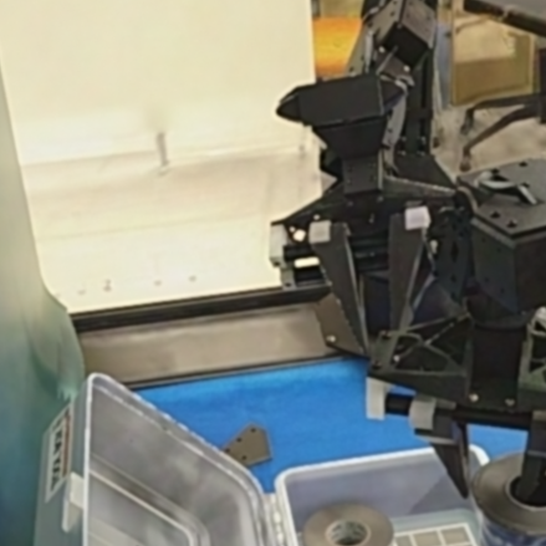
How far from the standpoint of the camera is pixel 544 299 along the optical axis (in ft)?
1.624

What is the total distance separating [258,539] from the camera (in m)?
0.851

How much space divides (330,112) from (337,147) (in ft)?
0.166

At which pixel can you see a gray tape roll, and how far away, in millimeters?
(366,519), 893 millimeters

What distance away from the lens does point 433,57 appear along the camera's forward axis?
1.136 m

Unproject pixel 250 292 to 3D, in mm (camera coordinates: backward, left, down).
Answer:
(-1314, 27, 24)

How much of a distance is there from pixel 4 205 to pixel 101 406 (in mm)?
296

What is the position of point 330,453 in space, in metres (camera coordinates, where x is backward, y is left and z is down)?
(-1.047, -0.055, 0.172)

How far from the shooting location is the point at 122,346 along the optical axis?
1.258 metres

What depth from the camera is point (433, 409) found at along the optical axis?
2.116 feet

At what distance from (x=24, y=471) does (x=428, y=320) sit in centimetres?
44.4

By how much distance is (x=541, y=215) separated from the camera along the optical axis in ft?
1.645

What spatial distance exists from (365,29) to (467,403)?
0.422 m

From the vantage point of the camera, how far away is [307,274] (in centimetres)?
83.4

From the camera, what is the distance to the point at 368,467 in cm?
91.0
